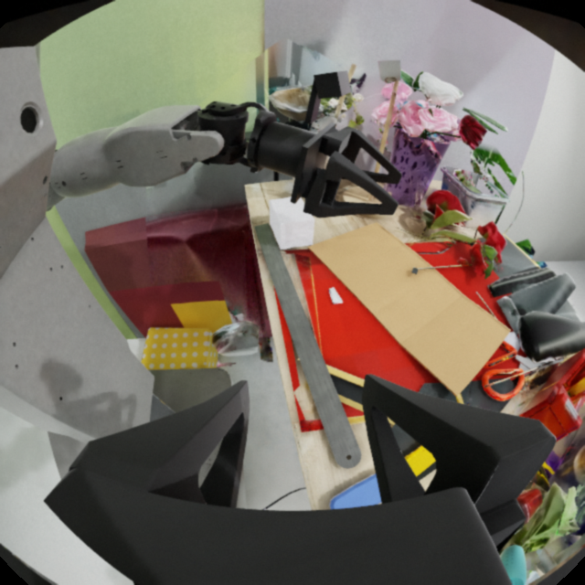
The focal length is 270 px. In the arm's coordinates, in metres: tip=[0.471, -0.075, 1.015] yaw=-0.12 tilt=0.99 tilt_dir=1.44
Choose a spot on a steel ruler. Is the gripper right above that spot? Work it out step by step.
Steel ruler: pixel (328, 401)
Going straight down, the gripper lands at: (289, 476)
Offset right in the image ≈ 0.037 m
Offset up in the image ≈ 0.053 m
Image right, in the arm's axes = (cos(yaw), sin(yaw)) = (cos(-0.12), sin(-0.12)) = (0.993, -0.120)
Image up, in the arm's axes = (-sin(yaw), cos(yaw)) = (0.120, 0.993)
Move = offset right × image right + offset up × image up = 0.037 × (0.993, -0.120) + 0.053 × (0.120, 0.993) = (0.043, 0.048) m
Goal = tip + move = (0.471, -0.075) + (0.043, 0.048) = (0.514, -0.027) m
Length of the move = √(0.043² + 0.048²) = 0.064 m
Lined up (within 0.02 m)? 0.064 ≥ 0.02, so no
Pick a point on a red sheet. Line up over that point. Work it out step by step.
Red sheet: pixel (381, 355)
Going straight down, the gripper lands at: (289, 476)
Offset right in the image ≈ 0.109 m
Offset up in the image ≈ 0.113 m
Image right, in the arm's axes = (cos(yaw), sin(yaw)) = (cos(-0.12), sin(-0.12)) = (0.993, -0.120)
Image up, in the arm's axes = (-sin(yaw), cos(yaw)) = (0.120, 0.993)
Move = offset right × image right + offset up × image up = 0.109 × (0.993, -0.120) + 0.113 × (0.120, 0.993) = (0.122, 0.099) m
Goal = tip + move = (0.471, -0.075) + (0.122, 0.099) = (0.593, 0.024) m
Length of the move = √(0.122² + 0.099²) = 0.157 m
Lined up before moving (within 0.02 m)? 0.157 ≥ 0.02, so no
